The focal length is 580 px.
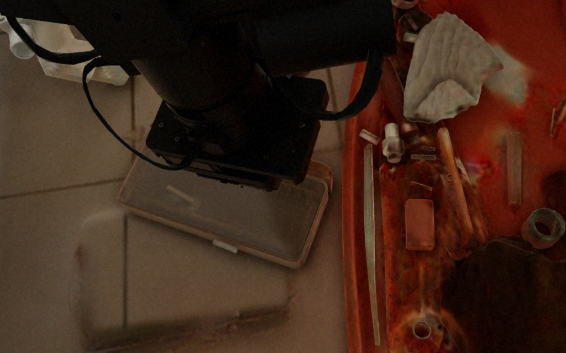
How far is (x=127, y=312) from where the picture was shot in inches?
19.99

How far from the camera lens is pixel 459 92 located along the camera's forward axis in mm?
504

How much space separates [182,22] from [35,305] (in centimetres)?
38.4

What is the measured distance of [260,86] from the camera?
31.1cm

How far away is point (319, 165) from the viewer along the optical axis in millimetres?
517

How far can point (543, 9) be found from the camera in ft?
1.934

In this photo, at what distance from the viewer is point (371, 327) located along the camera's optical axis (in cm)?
47.9

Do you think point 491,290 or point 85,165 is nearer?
point 491,290

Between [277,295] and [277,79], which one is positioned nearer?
[277,79]

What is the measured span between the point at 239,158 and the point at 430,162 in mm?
224

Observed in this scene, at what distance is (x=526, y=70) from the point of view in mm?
563

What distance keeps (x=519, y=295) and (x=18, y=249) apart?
435mm

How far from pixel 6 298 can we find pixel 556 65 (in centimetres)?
55.6

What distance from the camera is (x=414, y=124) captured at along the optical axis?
518mm

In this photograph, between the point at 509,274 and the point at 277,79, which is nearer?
the point at 277,79

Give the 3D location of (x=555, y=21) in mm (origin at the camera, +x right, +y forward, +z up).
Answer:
(271, 582, 155)

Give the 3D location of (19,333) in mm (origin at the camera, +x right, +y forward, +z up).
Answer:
(-230, 509, -138)
